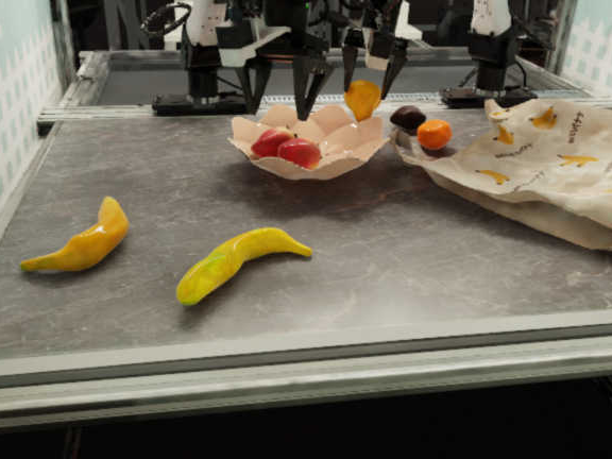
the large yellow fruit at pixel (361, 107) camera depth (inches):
41.2
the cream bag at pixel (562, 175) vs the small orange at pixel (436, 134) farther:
small orange
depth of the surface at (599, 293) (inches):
27.9
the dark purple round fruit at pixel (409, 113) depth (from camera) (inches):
45.4
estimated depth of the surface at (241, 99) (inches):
49.5
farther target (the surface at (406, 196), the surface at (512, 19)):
surface at (512, 19)
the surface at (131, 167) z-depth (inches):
38.9
